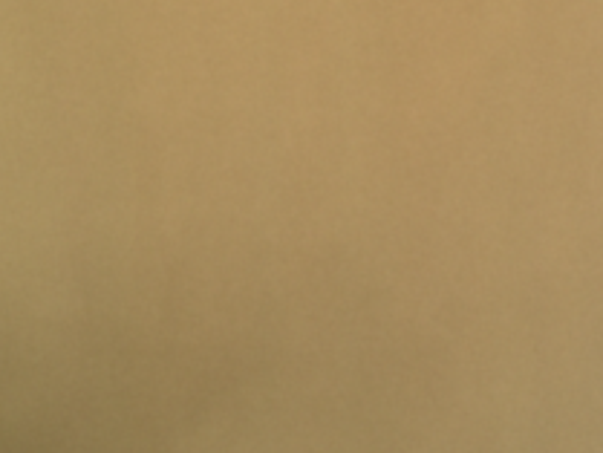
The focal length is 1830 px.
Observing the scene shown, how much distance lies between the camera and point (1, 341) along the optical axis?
0.073 m

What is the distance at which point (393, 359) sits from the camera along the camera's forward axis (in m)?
0.072

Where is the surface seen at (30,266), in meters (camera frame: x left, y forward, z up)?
(0.011, 0.074, -0.002)

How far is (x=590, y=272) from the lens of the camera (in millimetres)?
73

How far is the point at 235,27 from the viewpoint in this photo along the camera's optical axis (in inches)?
2.93

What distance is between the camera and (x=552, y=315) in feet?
0.238

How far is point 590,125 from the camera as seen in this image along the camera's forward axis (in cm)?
7.3

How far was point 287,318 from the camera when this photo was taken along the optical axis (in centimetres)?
7.3

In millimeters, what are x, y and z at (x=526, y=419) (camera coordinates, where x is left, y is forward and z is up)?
(-9, 72, -8)

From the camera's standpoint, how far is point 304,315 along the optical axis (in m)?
0.073

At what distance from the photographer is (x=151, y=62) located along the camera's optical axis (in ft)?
0.244

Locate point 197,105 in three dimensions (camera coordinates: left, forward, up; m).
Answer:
(0.004, 0.074, 0.005)
